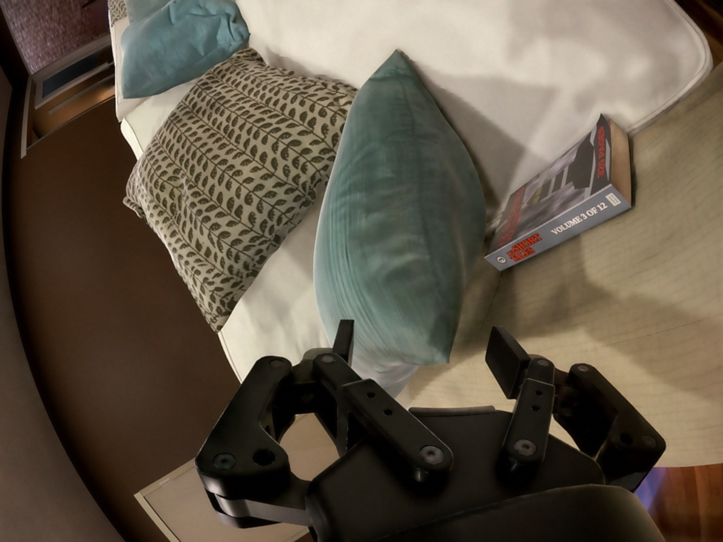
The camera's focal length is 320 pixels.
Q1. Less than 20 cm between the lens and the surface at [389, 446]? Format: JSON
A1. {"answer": true}

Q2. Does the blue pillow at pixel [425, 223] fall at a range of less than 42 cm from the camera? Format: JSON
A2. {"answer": true}

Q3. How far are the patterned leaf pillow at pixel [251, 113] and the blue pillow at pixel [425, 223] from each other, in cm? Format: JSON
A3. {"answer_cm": 39.9}

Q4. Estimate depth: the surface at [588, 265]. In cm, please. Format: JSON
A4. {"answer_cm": 19.0}

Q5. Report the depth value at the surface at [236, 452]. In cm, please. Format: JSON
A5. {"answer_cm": 6.6}

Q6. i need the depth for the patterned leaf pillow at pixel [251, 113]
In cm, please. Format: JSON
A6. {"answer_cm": 45.0}

